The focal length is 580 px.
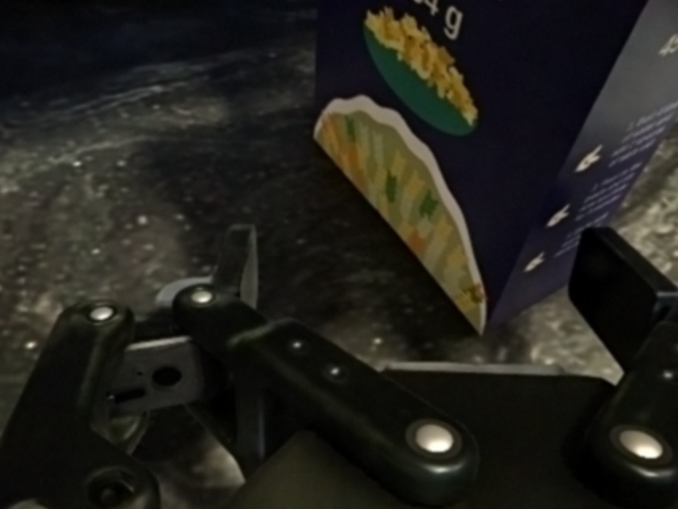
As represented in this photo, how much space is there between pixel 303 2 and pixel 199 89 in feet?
0.289

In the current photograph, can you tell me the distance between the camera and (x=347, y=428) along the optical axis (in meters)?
0.077

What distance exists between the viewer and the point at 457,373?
98mm

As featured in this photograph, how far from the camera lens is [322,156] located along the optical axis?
23.9 centimetres

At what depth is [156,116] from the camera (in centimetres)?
24.8

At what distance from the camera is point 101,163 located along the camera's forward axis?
0.229 metres

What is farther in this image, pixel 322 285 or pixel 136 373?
pixel 322 285

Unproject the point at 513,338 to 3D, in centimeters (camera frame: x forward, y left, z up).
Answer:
(19.2, -5.6, -2.7)

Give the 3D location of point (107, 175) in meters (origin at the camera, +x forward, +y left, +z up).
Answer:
(0.224, 0.092, 0.031)

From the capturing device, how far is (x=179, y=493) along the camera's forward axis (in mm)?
153

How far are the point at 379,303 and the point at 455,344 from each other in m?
0.028

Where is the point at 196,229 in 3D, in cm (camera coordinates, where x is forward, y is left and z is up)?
(21.1, 5.3, 0.9)

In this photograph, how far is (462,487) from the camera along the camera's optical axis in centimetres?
7.1

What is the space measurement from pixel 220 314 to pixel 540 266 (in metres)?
0.104

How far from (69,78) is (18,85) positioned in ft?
0.073

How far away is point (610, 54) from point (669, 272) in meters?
0.126

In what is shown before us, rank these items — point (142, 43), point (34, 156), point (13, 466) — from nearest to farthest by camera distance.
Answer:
point (13, 466) → point (34, 156) → point (142, 43)

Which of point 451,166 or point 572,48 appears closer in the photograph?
point 572,48

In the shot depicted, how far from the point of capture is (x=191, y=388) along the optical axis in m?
0.113

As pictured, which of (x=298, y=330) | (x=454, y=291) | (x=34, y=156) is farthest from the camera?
(x=34, y=156)

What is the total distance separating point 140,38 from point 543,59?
219 mm

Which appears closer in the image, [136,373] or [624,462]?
[624,462]

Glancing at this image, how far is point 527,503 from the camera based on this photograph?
74 millimetres
